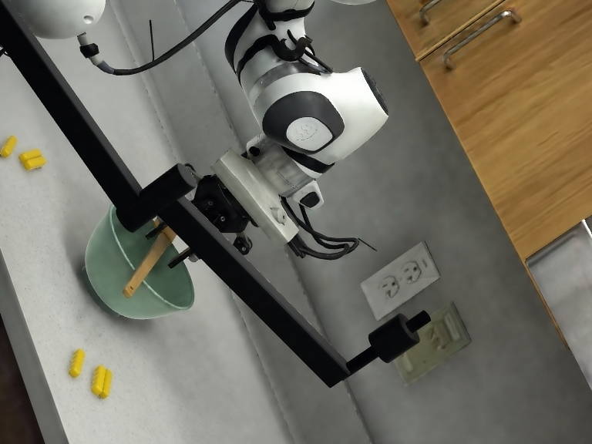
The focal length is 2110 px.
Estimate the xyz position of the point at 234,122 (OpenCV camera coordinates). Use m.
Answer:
(-0.094, -0.154, 3.253)

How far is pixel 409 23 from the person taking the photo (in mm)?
2695

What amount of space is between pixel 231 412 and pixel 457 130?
52.8cm

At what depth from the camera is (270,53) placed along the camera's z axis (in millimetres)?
2535

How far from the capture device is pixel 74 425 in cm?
244.5

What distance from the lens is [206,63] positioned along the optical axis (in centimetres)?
331.9

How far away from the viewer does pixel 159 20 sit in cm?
337.9

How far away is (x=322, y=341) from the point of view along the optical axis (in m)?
1.893

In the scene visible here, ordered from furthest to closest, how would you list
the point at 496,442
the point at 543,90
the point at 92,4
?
the point at 496,442
the point at 543,90
the point at 92,4

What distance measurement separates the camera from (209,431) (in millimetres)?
2756

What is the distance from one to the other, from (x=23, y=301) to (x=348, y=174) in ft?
2.389

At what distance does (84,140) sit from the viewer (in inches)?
71.19

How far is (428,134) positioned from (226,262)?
1257mm

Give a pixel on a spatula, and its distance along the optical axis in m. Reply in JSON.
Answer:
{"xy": [148, 263], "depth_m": 2.651}

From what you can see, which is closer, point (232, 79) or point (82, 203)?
point (82, 203)

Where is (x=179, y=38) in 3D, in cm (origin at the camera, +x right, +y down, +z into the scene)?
(-18.5, -29.0, 334.5)

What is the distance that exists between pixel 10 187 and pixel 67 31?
551 mm

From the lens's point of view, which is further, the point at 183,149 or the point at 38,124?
the point at 183,149
